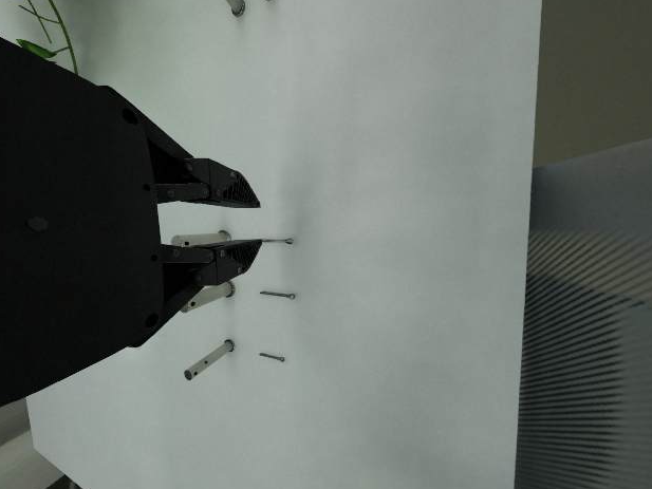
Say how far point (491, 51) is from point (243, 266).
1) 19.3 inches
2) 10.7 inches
2)
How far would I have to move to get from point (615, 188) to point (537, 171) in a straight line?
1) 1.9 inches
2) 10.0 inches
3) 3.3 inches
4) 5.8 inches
1)
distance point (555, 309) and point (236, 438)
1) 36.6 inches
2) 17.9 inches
2)
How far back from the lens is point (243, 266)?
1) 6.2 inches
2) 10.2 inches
1)
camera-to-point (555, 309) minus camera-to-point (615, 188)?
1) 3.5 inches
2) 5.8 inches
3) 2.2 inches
3)
